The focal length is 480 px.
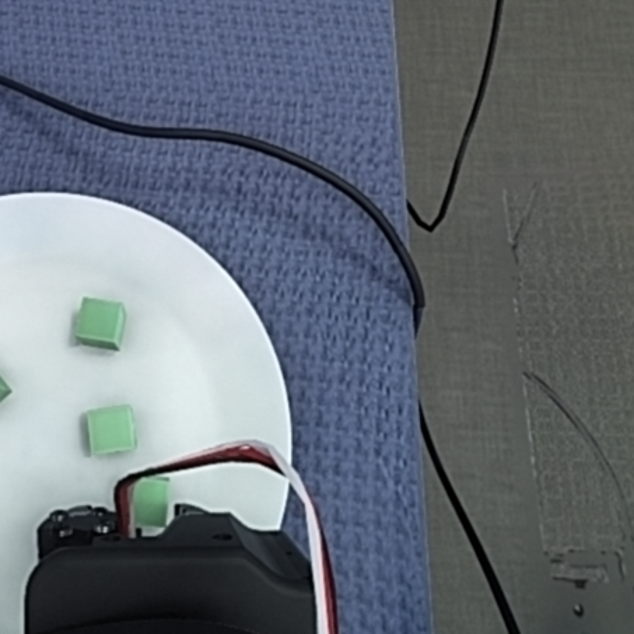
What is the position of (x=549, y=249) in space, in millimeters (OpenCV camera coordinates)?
(422, -130, 1222)

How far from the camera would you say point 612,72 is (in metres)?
1.384

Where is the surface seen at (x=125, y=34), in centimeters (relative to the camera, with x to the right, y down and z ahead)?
(-11.8, -16.9, 27.4)

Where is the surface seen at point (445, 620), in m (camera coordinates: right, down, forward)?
(0.198, 0.552, 0.962)

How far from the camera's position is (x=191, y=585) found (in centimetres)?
9.2

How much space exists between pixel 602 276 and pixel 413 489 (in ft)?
3.626

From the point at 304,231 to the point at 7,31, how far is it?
0.709 ft

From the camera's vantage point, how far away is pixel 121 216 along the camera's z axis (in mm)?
227

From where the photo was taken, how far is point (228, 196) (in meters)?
0.266

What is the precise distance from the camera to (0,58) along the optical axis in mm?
249

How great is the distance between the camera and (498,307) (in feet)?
3.796

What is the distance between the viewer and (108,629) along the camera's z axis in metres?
0.079

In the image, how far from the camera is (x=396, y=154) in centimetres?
29.9

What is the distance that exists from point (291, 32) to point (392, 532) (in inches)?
10.98

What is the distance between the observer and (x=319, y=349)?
0.258 m
